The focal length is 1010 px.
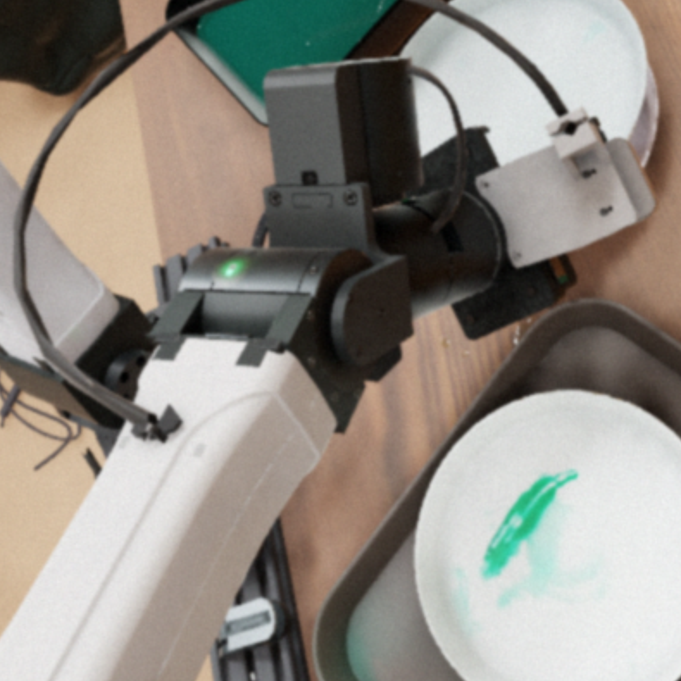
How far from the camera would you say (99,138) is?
2056 millimetres

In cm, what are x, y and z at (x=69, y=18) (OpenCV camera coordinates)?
(-49.6, -59.8, 192.1)

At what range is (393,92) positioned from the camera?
436mm

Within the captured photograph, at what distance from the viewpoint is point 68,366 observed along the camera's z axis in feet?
1.325

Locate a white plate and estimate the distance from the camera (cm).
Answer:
(561, 485), 59.7 cm

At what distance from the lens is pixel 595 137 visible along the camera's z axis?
1.492ft

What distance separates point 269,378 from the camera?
1.195 ft

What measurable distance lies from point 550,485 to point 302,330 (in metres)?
0.280

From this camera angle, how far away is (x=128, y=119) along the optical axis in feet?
6.655

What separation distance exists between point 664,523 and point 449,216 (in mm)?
225

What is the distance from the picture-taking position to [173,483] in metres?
0.347

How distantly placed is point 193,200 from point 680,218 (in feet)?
1.281

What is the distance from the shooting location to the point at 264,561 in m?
0.678

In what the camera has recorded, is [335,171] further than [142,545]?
Yes

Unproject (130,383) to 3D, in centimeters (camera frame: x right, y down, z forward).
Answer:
(-11.8, 2.4, 59.7)

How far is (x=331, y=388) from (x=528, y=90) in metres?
0.334
